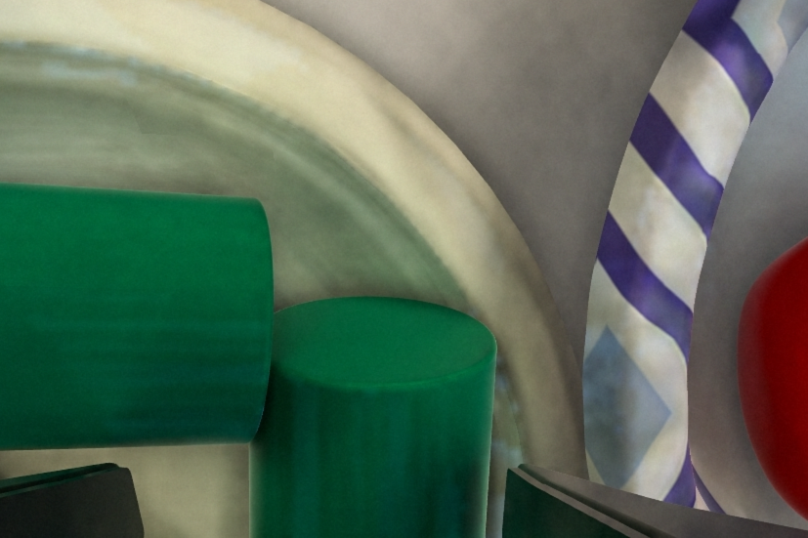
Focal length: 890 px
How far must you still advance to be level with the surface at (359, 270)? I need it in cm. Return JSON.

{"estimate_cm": 3.0}

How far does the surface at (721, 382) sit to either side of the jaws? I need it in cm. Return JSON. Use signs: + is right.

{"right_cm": 6.1}

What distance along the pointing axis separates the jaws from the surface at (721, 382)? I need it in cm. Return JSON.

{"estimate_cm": 4.2}

